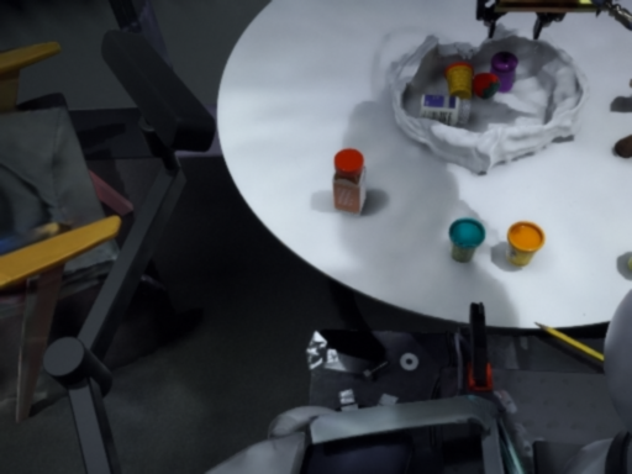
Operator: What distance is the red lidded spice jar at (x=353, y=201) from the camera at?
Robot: 0.9 meters from the camera.
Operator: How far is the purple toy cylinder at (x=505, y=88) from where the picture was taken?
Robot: Looks like 1.1 meters.
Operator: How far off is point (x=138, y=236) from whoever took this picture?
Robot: I'd say 0.5 meters.
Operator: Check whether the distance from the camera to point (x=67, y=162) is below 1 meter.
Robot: No
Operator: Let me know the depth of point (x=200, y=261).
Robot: It's roughly 1.8 meters from the lens.
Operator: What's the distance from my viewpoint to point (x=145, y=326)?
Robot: 1.7 meters or so.
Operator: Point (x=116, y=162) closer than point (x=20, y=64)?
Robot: No
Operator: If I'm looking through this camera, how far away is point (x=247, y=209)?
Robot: It's roughly 1.9 meters from the lens.
